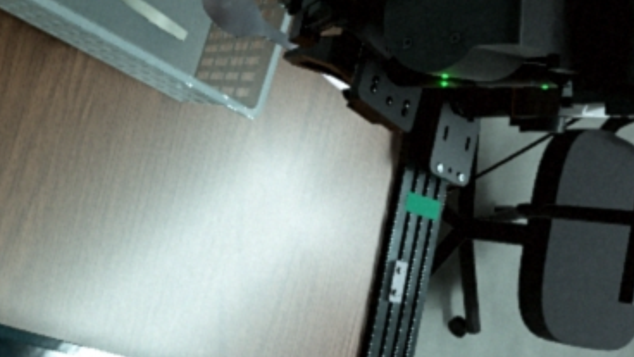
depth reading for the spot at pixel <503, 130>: 8 ft
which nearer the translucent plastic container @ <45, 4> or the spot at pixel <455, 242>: the translucent plastic container @ <45, 4>
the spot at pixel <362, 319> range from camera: 3 ft
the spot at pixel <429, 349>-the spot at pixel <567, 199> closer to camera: the spot at pixel <567, 199>
